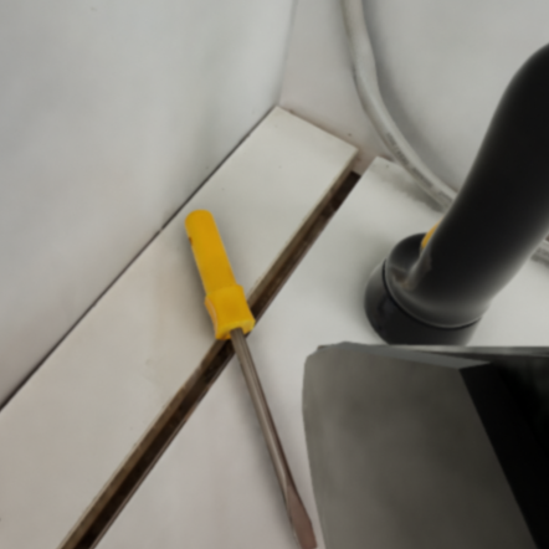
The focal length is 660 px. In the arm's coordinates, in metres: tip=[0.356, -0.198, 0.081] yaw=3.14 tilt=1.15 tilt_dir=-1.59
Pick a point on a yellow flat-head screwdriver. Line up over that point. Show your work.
Yellow flat-head screwdriver: pixel (219, 304)
Spot straight below the gripper: (158, 537)
Gap right in the picture ≈ 0.022 m
Gap up in the picture ≈ 0.080 m
Picture right, in the arm's axes = (cos(yaw), sin(yaw)) = (cos(3.14), sin(3.14)) = (-1.000, 0.002)
Picture up, in the arm's axes = (-sin(yaw), cos(yaw)) = (-0.002, -1.000)
Move = gap right × picture right + gap up × picture up = 0.022 × (-1.000, 0.002) + 0.080 × (-0.002, -1.000) = (-0.022, -0.080) m
Goal = tip + move = (0.356, -0.198) + (-0.022, -0.080) = (0.334, -0.278) m
Distance to move = √((-0.022)² + (-0.080)²) = 0.083 m
Lined up already (within 0.02 m)? 0.083 ≥ 0.02, so no
